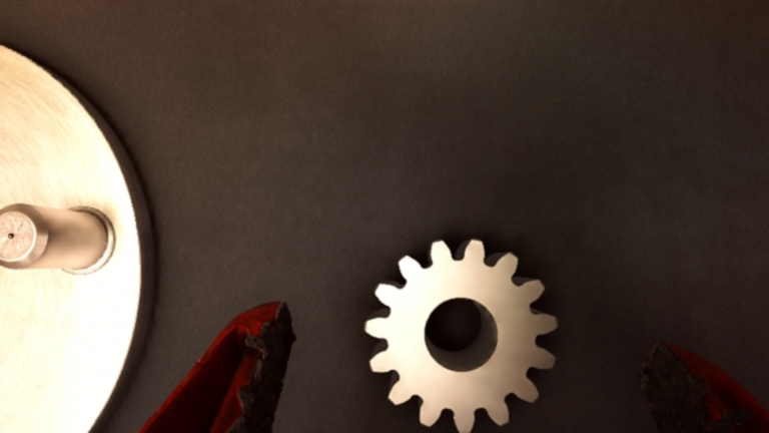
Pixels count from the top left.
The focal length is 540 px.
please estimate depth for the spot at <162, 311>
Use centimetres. 14.7
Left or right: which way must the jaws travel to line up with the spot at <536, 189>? right
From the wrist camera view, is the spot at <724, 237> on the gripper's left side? no
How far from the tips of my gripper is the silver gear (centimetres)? 2.0
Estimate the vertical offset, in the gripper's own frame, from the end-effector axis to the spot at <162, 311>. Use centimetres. down: 2.1
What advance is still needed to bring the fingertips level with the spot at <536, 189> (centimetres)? 5.6
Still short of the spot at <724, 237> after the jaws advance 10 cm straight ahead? no
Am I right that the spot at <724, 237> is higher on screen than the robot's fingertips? yes
